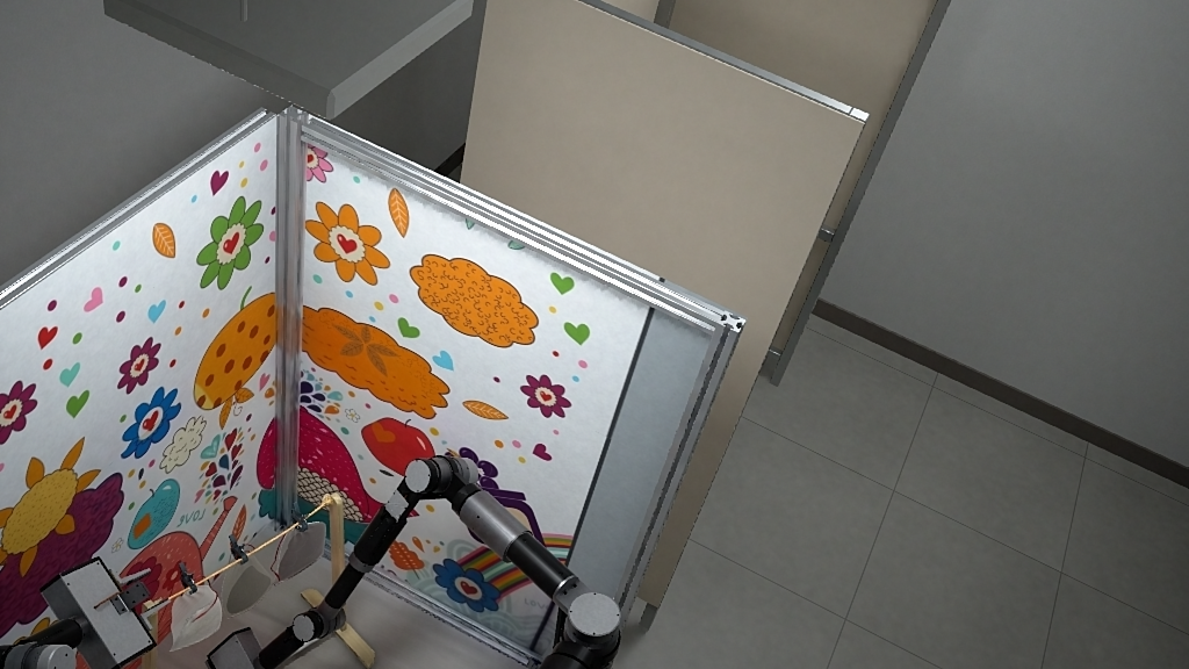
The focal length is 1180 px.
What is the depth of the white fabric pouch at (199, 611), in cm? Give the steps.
Actual size ~ 9.2 cm
Edge pixels: (170, 627), (220, 601)
Size in pixels = sqrt((220 - 170)**2 + (627 - 601)**2) = 56 px
Depth = focal length * actual size / size in pixels = 1180 * 9.2 / 56 = 193.9 cm
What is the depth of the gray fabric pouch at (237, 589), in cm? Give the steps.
Actual size ~ 9.2 cm
Edge pixels: (221, 603), (264, 568)
Size in pixels = sqrt((264 - 221)**2 + (603 - 568)**2) = 55 px
Depth = focal length * actual size / size in pixels = 1180 * 9.2 / 55 = 197.4 cm
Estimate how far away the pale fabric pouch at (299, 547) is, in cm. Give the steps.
Actual size ~ 11.5 cm
Edge pixels: (270, 567), (326, 530)
Size in pixels = sqrt((326 - 270)**2 + (567 - 530)**2) = 67 px
Depth = focal length * actual size / size in pixels = 1180 * 11.5 / 67 = 202.5 cm
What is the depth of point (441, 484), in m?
2.028
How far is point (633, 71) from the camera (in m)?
2.380
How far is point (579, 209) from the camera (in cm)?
264.7
